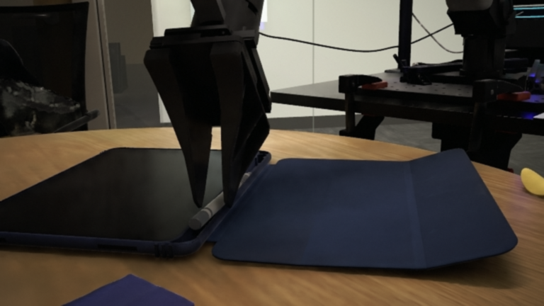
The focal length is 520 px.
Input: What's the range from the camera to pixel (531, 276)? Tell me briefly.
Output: From the lens, pixel (531, 276) is about 308 mm away.
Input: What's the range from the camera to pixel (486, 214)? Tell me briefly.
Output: From the lens, pixel (486, 214) is about 353 mm away.
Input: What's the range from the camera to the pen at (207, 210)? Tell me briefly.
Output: From the lens, the pen at (207, 210) is about 376 mm away.
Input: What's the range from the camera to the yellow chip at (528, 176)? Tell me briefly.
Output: From the lens, the yellow chip at (528, 176) is about 460 mm away.
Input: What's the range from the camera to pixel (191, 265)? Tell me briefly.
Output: From the lens, pixel (191, 265) is about 336 mm away.
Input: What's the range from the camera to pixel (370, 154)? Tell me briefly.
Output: From the lens, pixel (370, 154) is about 592 mm away.
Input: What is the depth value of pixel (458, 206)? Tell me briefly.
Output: Pixel (458, 206) appears at a camera distance of 383 mm.
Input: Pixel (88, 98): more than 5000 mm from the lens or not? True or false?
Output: false
